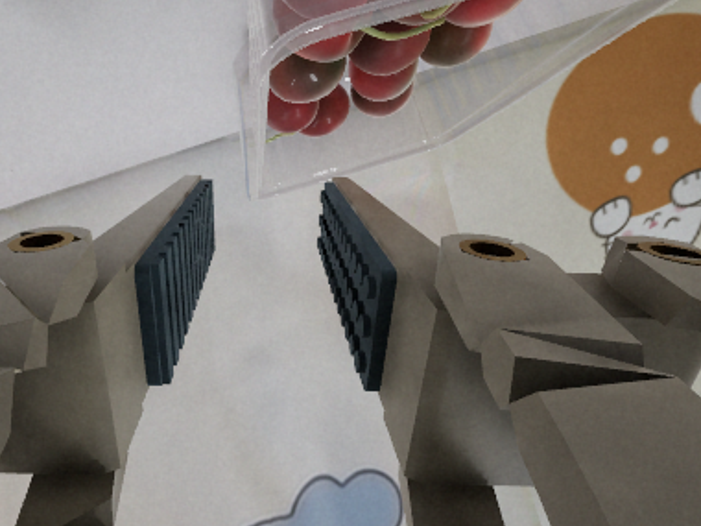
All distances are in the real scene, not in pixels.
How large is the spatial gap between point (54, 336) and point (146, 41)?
0.13 meters

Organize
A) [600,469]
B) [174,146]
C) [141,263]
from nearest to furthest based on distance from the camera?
1. [600,469]
2. [141,263]
3. [174,146]

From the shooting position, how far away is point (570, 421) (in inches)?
0.87

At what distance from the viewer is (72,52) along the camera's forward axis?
0.377 feet

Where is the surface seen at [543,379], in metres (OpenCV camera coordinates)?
(0.011, 0.007, 0.027)

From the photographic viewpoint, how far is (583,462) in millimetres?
20

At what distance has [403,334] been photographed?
0.163 ft

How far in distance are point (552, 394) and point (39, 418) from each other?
4.6 cm

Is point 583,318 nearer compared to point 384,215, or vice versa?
point 583,318

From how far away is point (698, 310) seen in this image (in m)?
0.04

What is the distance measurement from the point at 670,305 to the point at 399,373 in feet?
0.08

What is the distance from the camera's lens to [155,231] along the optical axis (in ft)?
0.18

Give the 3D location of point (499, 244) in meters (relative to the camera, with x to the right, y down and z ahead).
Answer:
(0.014, -0.002, 0.045)

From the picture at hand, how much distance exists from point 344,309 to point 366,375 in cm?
1.4

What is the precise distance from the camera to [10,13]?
90 millimetres

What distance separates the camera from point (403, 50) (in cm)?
14.7

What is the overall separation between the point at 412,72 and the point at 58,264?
179 mm

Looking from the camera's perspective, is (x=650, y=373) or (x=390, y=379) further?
(x=390, y=379)

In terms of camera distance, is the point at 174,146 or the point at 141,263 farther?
the point at 174,146

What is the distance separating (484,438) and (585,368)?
24mm

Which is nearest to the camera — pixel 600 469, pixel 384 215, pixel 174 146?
pixel 600 469

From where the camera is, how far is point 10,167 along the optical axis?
172mm

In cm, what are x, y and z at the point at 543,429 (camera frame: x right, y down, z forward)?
(0.9, 0.8, 2.3)
